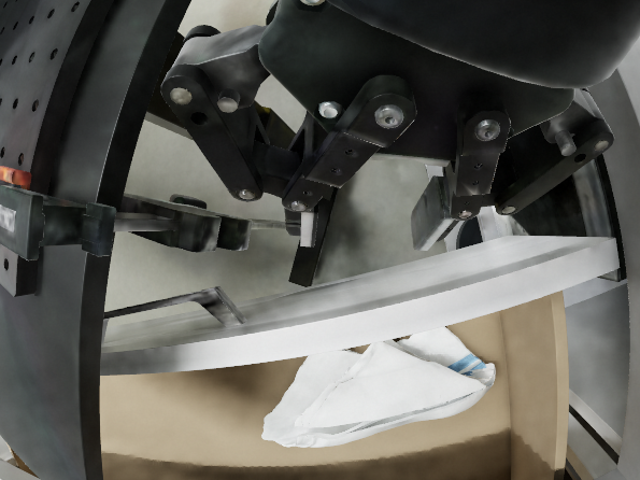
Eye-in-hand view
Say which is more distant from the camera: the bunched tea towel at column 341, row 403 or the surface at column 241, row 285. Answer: surface at column 241, row 285
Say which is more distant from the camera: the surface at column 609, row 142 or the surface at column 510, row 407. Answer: surface at column 510, row 407
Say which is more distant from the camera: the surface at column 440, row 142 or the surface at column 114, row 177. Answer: surface at column 114, row 177
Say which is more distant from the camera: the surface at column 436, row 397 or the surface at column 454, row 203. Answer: surface at column 436, row 397
